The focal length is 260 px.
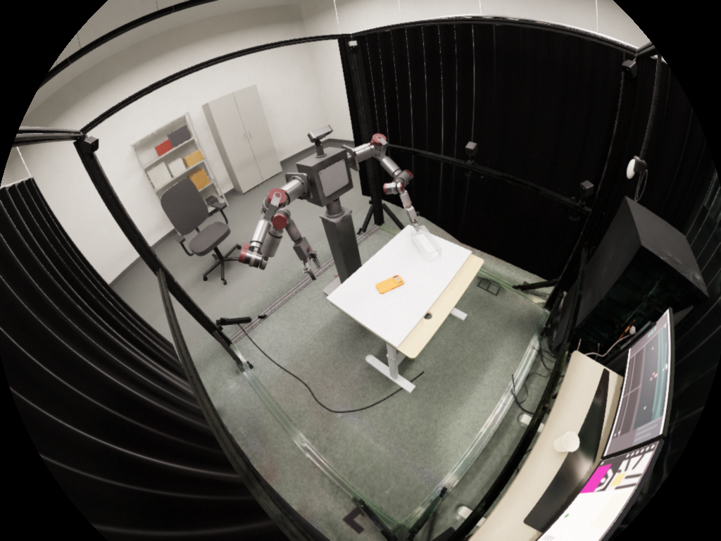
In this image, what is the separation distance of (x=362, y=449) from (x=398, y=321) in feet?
2.990

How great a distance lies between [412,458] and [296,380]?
1.006 m

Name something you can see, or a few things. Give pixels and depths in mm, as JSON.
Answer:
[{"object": "clear plastic tray", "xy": [429, 253], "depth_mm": 1452}]

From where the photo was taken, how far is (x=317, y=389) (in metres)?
1.690

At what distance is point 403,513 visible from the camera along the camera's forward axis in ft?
3.323

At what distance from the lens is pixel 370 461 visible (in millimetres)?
1287

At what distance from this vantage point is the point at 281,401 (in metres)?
1.646

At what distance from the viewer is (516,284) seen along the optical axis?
2034mm

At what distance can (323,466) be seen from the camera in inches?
50.17

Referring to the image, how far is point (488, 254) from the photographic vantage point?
2.341 meters

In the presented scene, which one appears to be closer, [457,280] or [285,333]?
[457,280]

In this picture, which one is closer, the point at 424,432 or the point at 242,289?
the point at 424,432

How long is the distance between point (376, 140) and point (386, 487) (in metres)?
2.199

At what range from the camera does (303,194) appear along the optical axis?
1.376 m

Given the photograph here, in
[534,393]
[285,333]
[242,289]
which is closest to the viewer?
[534,393]

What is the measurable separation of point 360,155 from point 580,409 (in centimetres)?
182.8

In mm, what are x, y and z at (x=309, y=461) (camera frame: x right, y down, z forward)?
(-334, 1250, 1319)

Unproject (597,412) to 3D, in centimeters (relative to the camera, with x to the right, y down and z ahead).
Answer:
(100.3, 60.1, 62.1)
